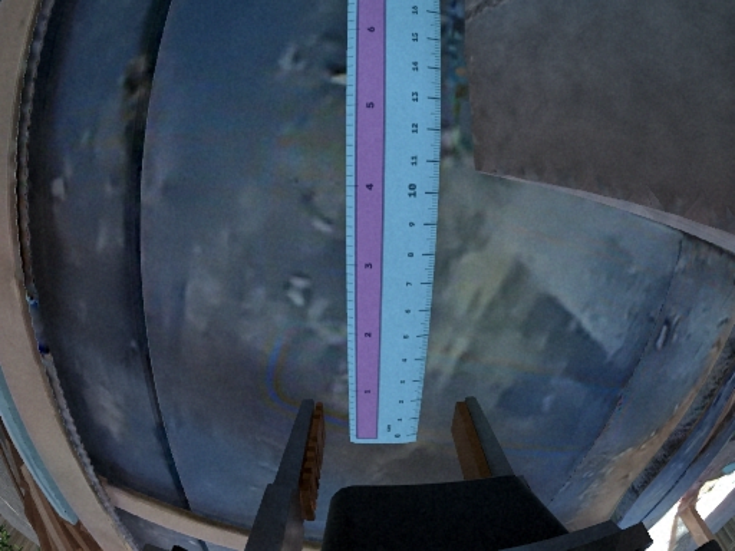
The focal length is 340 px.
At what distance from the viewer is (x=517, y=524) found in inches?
0.94

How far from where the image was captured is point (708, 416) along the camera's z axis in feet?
0.438

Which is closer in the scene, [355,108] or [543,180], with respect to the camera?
[543,180]

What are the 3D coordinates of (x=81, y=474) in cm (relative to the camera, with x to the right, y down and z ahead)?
(-19.2, 13.4, 14.6)

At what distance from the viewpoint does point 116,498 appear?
0.162 metres

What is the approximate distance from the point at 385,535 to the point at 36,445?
28.1 centimetres

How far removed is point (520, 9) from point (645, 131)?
0.045 meters

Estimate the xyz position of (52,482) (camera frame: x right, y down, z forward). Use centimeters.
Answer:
(-25.9, 17.1, 15.9)

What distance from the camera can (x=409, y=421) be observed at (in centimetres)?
13.4

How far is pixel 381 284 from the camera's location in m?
0.114

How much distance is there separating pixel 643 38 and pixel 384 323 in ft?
0.361

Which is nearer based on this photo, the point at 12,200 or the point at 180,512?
the point at 12,200

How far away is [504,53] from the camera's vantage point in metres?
0.071

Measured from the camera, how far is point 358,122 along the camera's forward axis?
0.097 m

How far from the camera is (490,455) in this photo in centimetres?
8.3

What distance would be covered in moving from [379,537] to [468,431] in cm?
7.9

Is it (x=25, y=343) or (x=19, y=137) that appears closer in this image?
(x=19, y=137)

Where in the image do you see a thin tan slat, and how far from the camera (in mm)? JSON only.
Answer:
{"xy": [155, 515], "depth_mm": 164}
